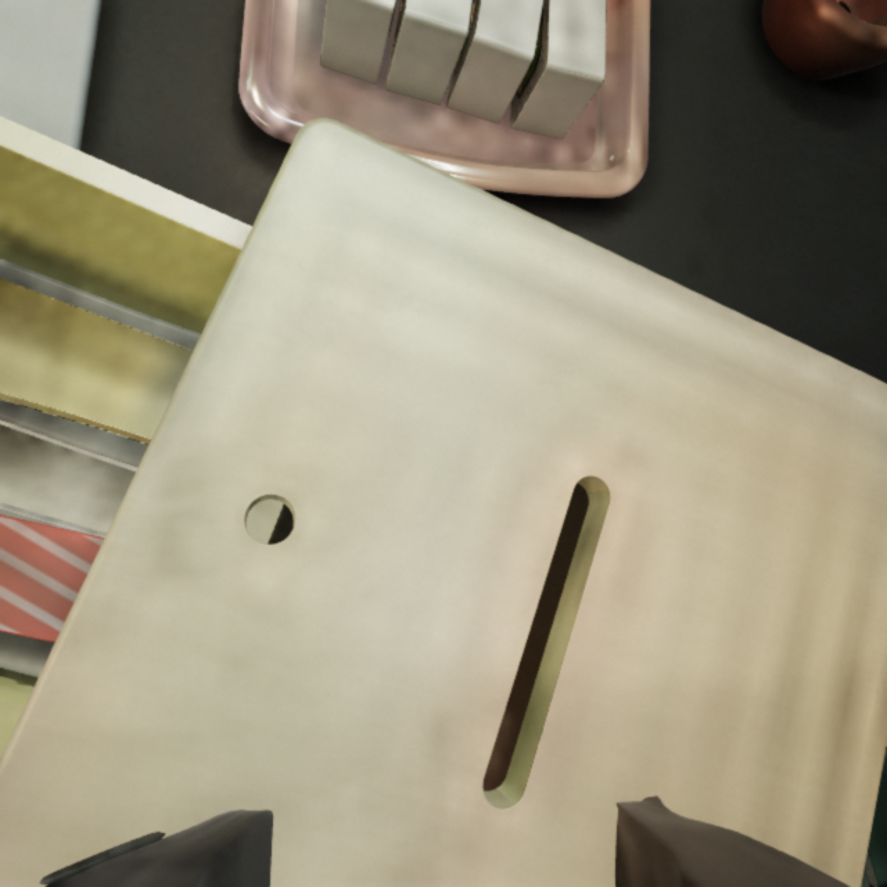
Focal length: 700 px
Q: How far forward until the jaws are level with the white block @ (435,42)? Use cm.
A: Approx. 17.4 centimeters
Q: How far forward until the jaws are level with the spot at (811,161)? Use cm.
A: Approx. 24.9 centimeters
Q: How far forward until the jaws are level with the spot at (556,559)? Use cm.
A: Approx. 15.7 centimeters
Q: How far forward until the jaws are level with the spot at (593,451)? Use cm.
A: Approx. 6.4 centimeters
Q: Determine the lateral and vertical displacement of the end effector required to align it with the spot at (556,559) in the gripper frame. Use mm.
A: Right: 38 millimeters; down: 23 millimeters
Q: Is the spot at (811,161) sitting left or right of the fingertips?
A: Right
